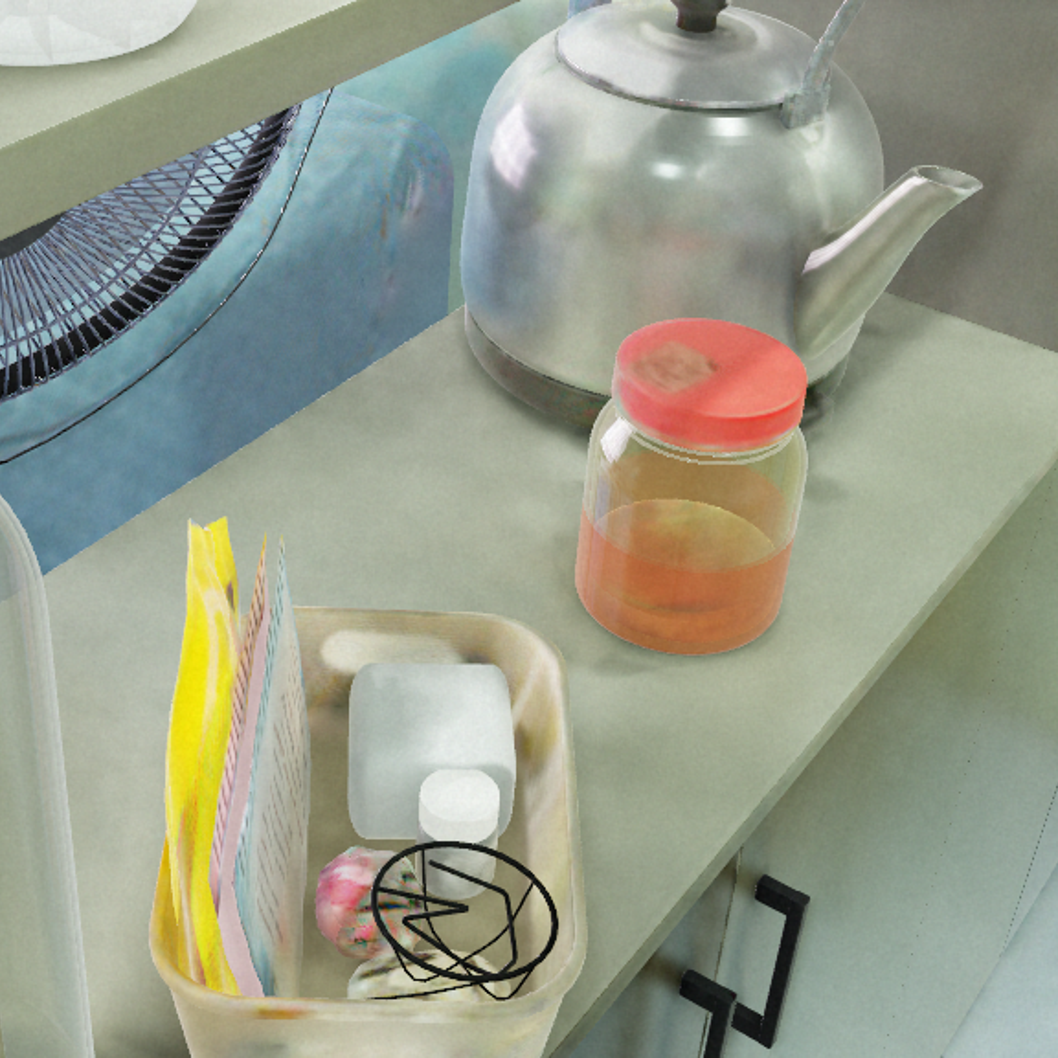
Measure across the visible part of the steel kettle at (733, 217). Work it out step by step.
Actual span ≈ 25.7 cm
Endpoints: (464, 217), (940, 217)
Apparent span = 940 - 464 = 476 px
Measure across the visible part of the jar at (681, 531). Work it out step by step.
Actual span ≈ 9.7 cm
Endpoints: (580, 517), (791, 548)
Apparent span = √((791 - 580)² + (548 - 517)²) = 213 px
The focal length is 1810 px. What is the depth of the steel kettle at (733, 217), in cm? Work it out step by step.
Distance = focal length · actual span / apparent span = 1810 · 25.7 / 476 = 97.7 cm
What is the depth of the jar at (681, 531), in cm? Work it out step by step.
Distance = focal length · actual span / apparent span = 1810 · 9.7 / 213 = 82.4 cm
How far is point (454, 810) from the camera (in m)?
0.684
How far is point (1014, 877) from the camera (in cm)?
165.6
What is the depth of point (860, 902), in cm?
107.6
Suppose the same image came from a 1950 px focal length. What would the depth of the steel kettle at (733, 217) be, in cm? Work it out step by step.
Distance = focal length · actual span / apparent span = 1950 · 25.7 / 476 = 105.3 cm
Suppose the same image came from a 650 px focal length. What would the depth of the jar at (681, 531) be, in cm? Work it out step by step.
Distance = focal length · actual span / apparent span = 650 · 9.7 / 213 = 29.6 cm
